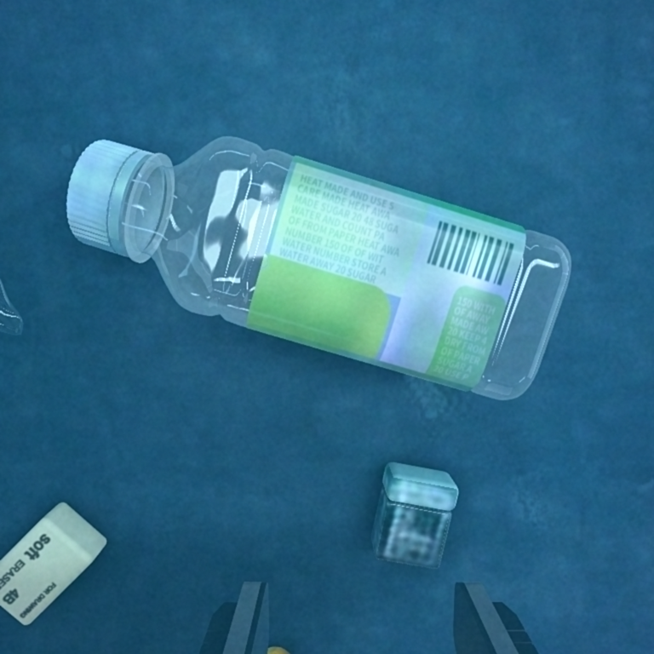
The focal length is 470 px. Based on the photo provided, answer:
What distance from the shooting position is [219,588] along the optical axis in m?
0.206

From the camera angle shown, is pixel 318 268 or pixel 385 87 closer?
pixel 318 268

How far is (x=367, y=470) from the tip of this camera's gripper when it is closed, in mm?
69

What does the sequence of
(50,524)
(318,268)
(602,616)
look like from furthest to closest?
(602,616) > (50,524) > (318,268)

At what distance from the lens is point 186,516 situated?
202 mm

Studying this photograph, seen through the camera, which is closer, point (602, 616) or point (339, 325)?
point (339, 325)

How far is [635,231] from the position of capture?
0.193 metres

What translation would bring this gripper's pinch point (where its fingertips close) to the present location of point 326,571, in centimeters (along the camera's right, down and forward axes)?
(-1.0, 2.3, 6.9)

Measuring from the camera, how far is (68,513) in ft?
0.638

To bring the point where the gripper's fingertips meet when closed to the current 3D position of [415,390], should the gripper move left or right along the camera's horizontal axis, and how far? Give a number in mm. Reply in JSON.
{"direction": "right", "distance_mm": 27}

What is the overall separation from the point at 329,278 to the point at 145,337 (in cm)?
9.5

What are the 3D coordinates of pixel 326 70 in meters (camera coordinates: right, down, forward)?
(0.000, -0.099, 0.183)

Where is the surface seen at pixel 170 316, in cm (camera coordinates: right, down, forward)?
(-6.3, -0.4, 19.2)

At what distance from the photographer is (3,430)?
196mm

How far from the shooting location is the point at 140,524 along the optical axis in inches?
7.93

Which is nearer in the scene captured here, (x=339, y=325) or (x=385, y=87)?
(x=339, y=325)

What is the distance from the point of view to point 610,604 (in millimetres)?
211

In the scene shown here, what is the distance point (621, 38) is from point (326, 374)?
17.6 cm

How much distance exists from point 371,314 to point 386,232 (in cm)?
2.4

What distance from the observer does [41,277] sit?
7.45 inches

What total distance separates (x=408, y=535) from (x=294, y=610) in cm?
6.6

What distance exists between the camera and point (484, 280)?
0.455ft

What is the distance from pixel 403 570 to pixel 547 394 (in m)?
0.099

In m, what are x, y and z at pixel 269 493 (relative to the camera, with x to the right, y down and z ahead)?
(-0.024, 0.071, 0.201)

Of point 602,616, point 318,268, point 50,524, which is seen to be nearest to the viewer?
point 318,268

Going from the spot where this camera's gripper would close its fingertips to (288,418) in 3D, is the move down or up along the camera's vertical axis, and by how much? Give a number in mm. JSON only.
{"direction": "up", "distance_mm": 46}

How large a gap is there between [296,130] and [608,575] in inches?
9.16
